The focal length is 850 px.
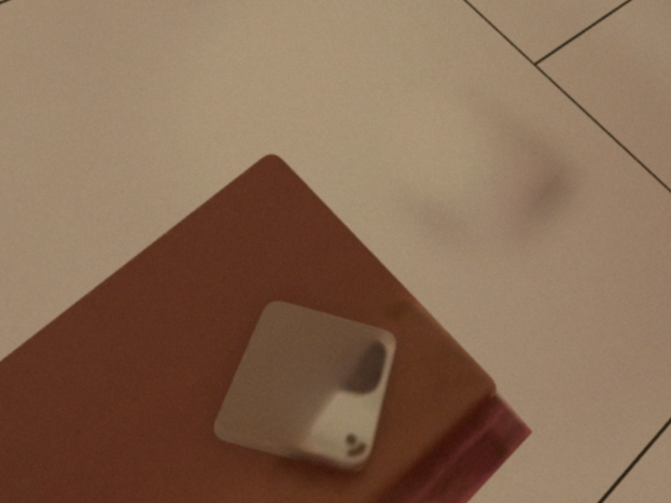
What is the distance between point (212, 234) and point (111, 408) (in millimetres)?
117

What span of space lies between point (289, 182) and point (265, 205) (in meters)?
0.02

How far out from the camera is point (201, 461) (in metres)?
0.42

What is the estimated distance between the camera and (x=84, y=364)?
43.2cm

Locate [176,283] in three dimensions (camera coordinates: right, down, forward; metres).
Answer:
(-0.088, 0.018, 0.467)

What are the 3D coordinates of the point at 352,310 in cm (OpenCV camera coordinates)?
(1.0, 3.4, 48.6)

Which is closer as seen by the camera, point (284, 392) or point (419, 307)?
point (284, 392)

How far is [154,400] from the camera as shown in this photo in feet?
1.42

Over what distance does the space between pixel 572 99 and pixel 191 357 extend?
2.936 feet

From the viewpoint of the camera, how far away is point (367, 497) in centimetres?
43.4

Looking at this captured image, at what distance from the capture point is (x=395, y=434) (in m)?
0.46

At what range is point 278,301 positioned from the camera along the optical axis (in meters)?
0.48

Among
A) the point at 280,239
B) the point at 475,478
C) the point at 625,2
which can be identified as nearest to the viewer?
the point at 475,478

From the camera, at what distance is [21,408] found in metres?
0.41

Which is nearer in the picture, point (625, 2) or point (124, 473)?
point (124, 473)

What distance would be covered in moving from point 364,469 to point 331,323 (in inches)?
3.15

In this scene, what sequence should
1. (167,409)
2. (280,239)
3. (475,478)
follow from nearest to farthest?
(167,409)
(475,478)
(280,239)

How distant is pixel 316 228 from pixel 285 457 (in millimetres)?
141

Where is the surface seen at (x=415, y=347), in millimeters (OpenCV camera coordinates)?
(46, 55, 484)

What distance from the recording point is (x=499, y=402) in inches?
19.29

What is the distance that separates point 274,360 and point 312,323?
0.03m

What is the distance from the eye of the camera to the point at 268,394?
436mm
